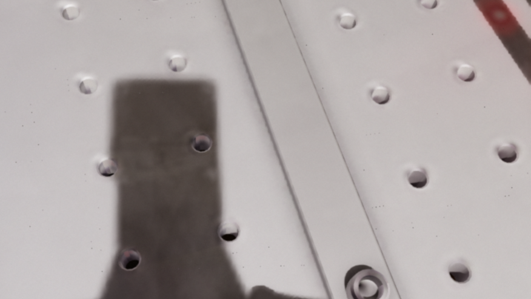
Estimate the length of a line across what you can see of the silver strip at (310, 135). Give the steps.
Real size ≈ 1.5 cm
Opposite edges: (275, 149), (332, 128)
Apparent size = √((332 - 275)² + (149 - 128)²) = 61 px
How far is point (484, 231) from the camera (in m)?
0.152
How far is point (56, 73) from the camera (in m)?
0.169
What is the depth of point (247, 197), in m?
0.155
